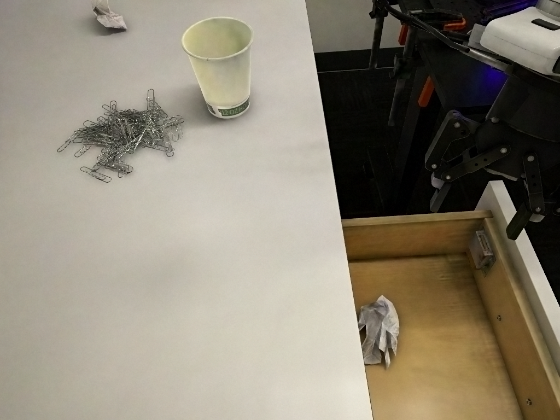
As for the point at (266, 144) and the point at (79, 300), the farther away is the point at (266, 144).
The camera is separated from the white paper cup at pixel (217, 71) by 55.7 cm.
In this photo, of the point at (549, 219) and the crumpled white paper at pixel (375, 317), the more distant one is the point at (549, 219).
Measured in 3D, the distance from the white paper cup at pixel (217, 71) to the crumpled white paper at pixel (375, 317) is 36.2 cm.
The point at (200, 148) sits 60.1 cm from the camera.
In camera coordinates, the point at (249, 173) has a depth of 57.2 cm.
Measured from the camera, the point at (427, 392) is 56.2 cm away.
